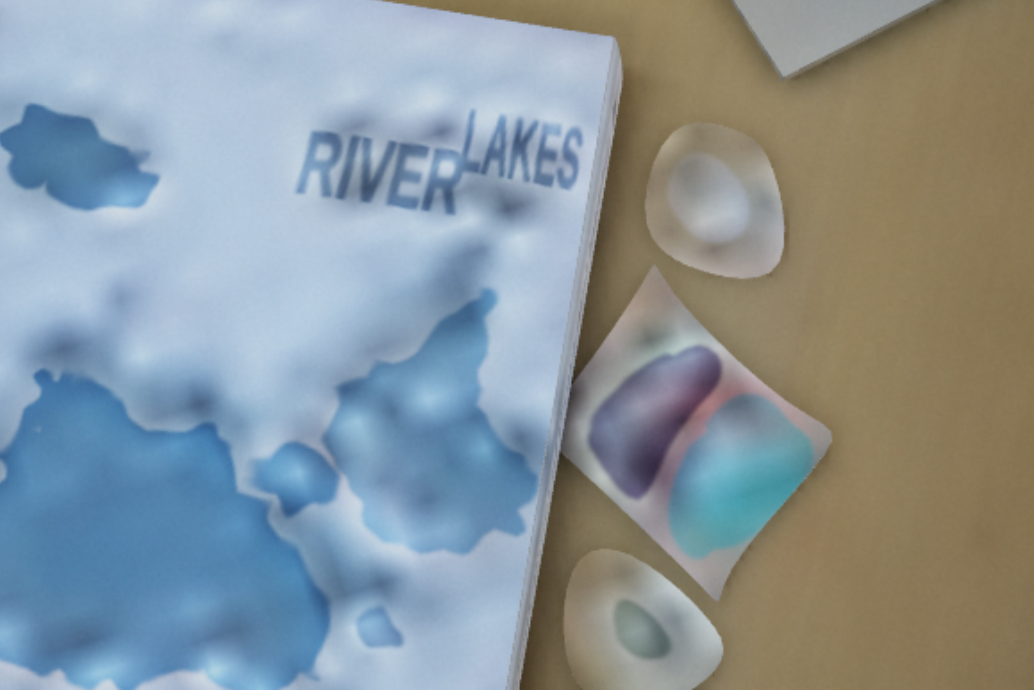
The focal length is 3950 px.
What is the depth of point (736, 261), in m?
1.133
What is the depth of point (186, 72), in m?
1.129
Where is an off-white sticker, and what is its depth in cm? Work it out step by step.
Location: (629, 640)
Edge pixels: (564, 619), (706, 619)
Apparent size = 706 - 564 = 142 px
Real size: about 3.9 cm
Distance from the camera = focal length * real size / apparent size = 3950 * 3.9 / 142 = 108.5 cm
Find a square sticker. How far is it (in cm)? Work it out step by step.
Location: (652, 370)
Edge pixels: (598, 350), (773, 516)
Apparent size = sqrt((773 - 598)^2 + (516 - 350)^2) = 241 px
Real size: about 6.9 cm
Distance from the camera = focal length * real size / apparent size = 3950 * 6.9 / 241 = 113.1 cm
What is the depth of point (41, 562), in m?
1.081
